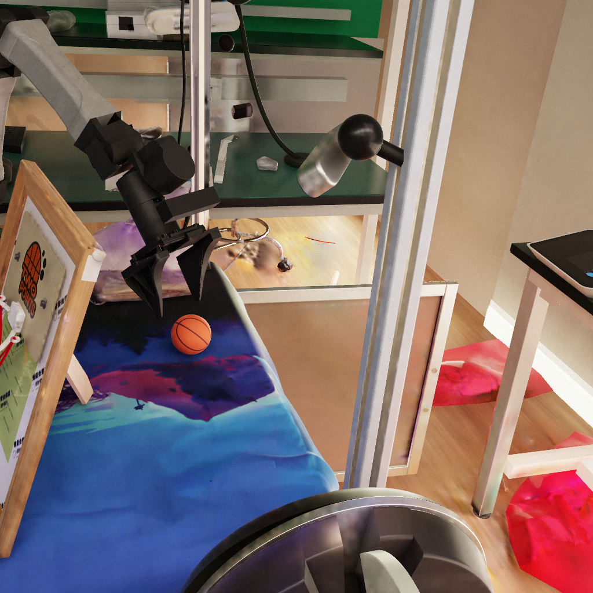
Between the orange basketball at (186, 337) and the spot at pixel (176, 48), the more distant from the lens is the spot at pixel (176, 48).
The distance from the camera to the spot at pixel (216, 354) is 105.9 cm.
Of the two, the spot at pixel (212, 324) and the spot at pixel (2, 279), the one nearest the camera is the spot at pixel (2, 279).
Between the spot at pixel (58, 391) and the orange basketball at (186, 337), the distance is 37.9 cm.
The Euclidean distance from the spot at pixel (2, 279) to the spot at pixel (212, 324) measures 39.7 cm.
